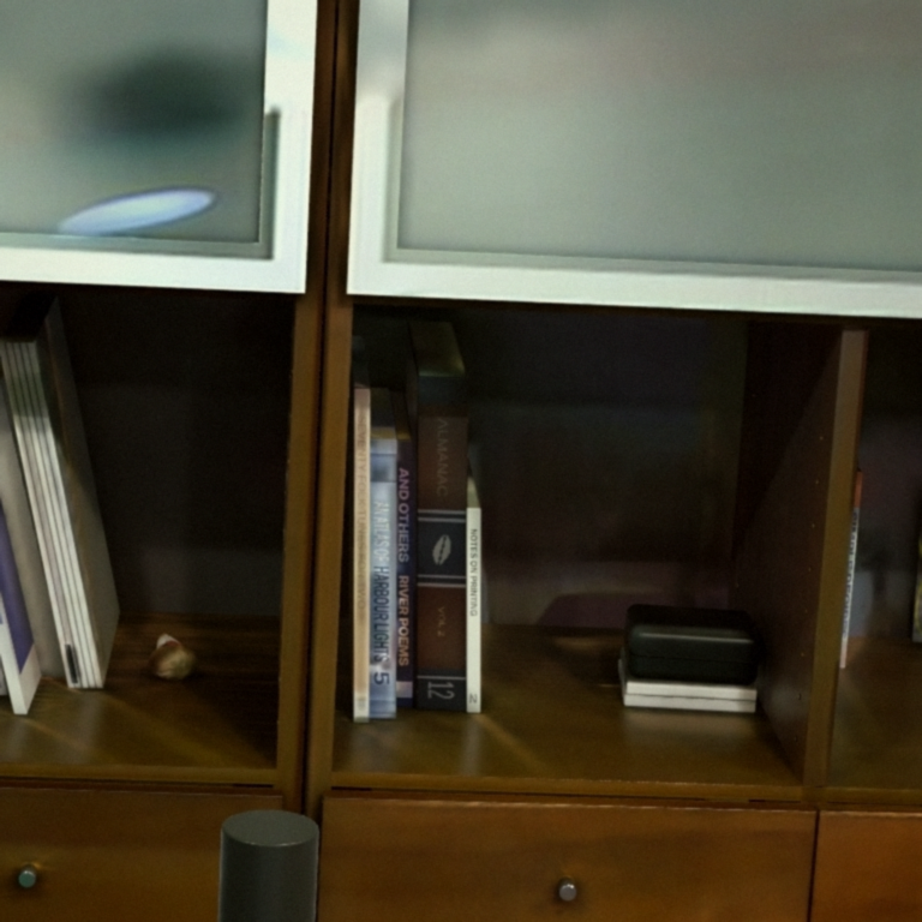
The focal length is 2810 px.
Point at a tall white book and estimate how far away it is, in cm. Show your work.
Position in the image: (77, 580)
Opposite edges: (23, 296), (101, 687)
Span in pixels = √((101 − 23)² + (687 − 296)²) = 399 px
Physical span ≈ 31.7 cm
Distance = focal length × physical span / span in pixels = 2810 × 31.7 / 399 = 223.3 cm
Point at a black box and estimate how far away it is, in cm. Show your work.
Position in the image: (668, 635)
Opposite edges: (624, 640), (759, 649)
Span in pixels = √((759 − 624)² + (649 − 640)²) = 135 px
Physical span ≈ 10.5 cm
Distance = focal length × physical span / span in pixels = 2810 × 10.5 / 135 = 218.6 cm
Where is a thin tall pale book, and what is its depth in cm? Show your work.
Position in the image: (361, 543)
Opposite edges: (359, 336), (359, 722)
Span in pixels = 722 − 336 = 386 px
Physical span ≈ 30.5 cm
Distance = focal length × physical span / span in pixels = 2810 × 30.5 / 386 = 222.0 cm
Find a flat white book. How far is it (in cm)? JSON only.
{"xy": [741, 694], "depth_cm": 215.1}
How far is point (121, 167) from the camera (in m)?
1.858
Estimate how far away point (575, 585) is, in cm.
235.0
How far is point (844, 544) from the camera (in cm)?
196.1
